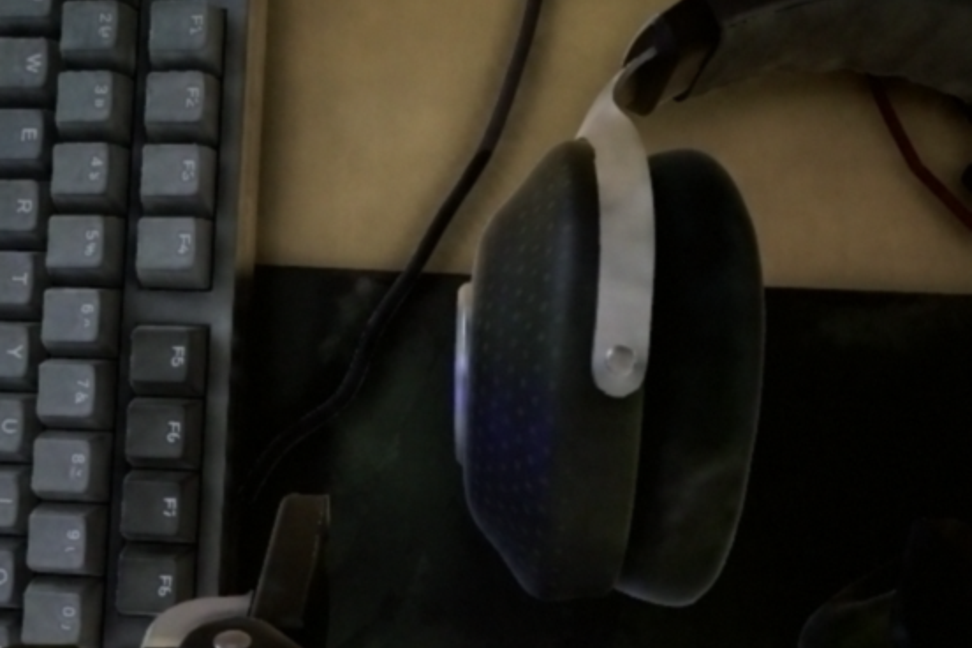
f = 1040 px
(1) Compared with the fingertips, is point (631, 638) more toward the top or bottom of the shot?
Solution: Bottom
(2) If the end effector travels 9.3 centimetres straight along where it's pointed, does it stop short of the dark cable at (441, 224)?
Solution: Yes
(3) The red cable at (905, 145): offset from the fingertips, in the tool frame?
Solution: 11.3 centimetres to the right, then 4.5 centimetres up, then 15.8 centimetres forward
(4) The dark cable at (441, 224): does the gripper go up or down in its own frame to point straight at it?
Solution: Up
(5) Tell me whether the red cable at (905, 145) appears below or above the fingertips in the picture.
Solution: Above
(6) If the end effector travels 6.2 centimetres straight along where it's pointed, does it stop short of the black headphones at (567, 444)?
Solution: No
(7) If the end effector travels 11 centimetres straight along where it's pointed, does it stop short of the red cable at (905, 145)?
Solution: Yes
